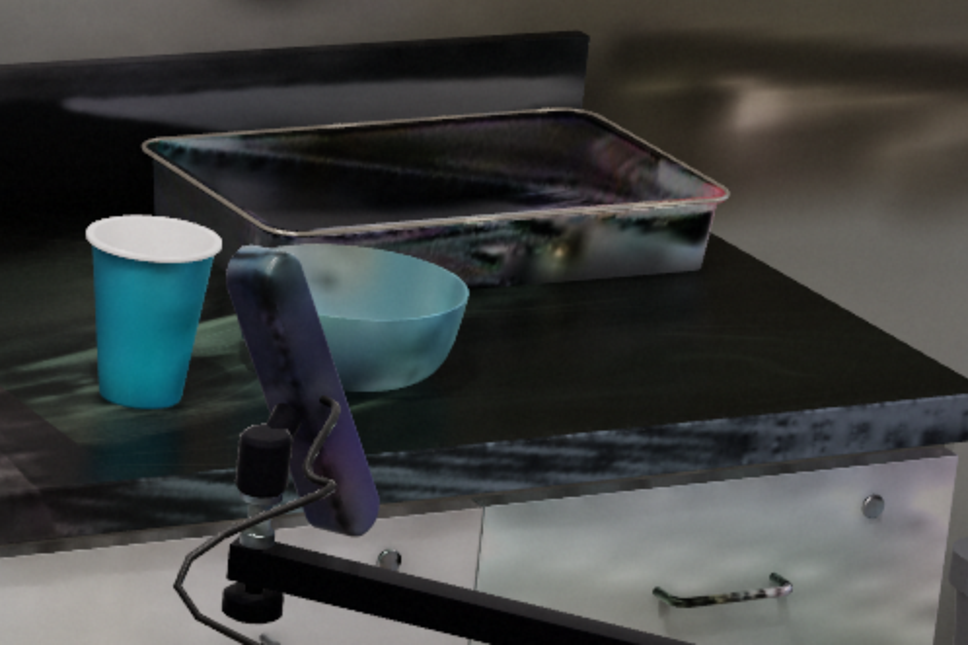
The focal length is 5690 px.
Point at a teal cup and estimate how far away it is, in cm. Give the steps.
Pixel: (148, 285)
Edge pixels: (153, 216), (153, 409)
Apparent span = 409 - 216 = 193 px
Physical span ≈ 13.9 cm
Depth = focal length × physical span / apparent span = 5690 × 13.9 / 193 = 409.8 cm
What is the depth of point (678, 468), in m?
4.098
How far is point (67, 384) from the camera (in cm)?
403.3
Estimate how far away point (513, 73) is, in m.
4.647
